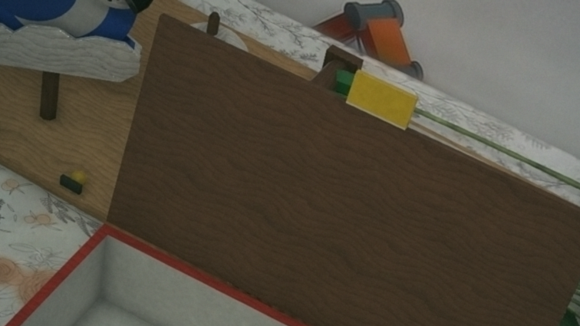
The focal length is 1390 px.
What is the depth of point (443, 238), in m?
0.928
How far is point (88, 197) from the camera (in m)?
1.140
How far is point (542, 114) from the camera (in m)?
1.339
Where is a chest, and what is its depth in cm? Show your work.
Location: (410, 254)
Endpoints: (138, 96), (565, 312)
Span in the image = √((565 − 138)² + (312 − 96)²) = 479 px
Physical span ≈ 32.9 cm
Distance = focal length × physical span ÷ span in the image = 1390 × 32.9 ÷ 479 = 95.5 cm
